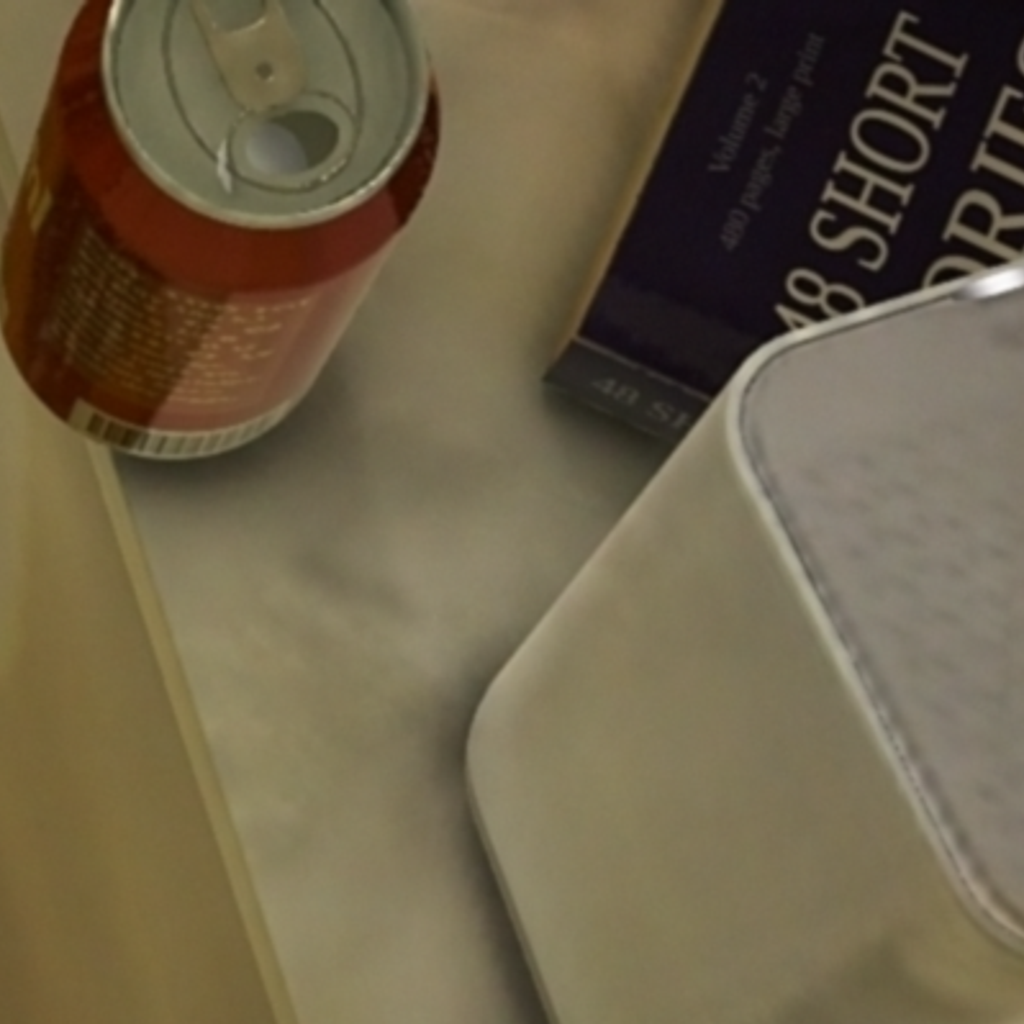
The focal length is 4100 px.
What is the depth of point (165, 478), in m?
0.776
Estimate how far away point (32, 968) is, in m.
1.175
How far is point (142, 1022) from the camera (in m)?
1.033
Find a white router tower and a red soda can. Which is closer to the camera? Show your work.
White router tower: at (1009, 614), depth ~ 57.8 cm
Red soda can: at (209, 170), depth ~ 66.3 cm
Compare the depths: 57.8 < 66.3
Closer to the camera: white router tower
